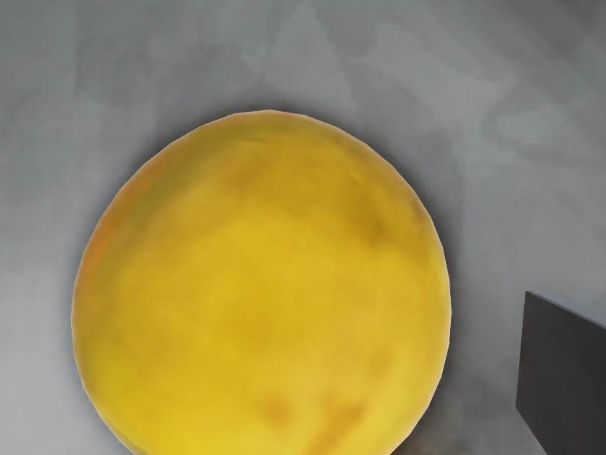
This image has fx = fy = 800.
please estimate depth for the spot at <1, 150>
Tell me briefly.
Looks like 161 millimeters.

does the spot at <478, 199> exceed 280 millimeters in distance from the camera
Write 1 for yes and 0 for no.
0

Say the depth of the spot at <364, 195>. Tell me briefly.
Roughly 133 millimeters from the viewpoint.

